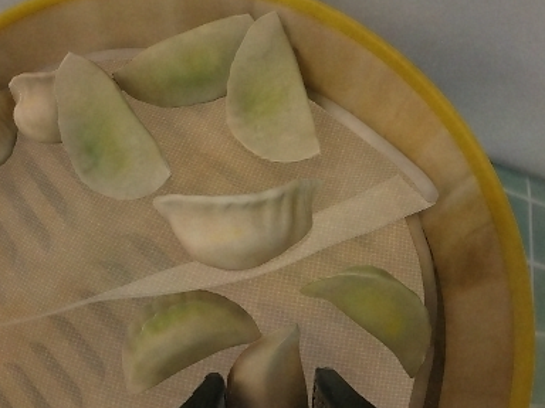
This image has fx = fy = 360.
**How wide do my fingers need to spread to hold the green dumpling at (256, 71) (metres)? A rough figure will do.**
0.03 metres

**Compare the depth of the white dumpling at (233, 223) and the green dumpling at (256, 71); which is closer to the camera?**
The white dumpling

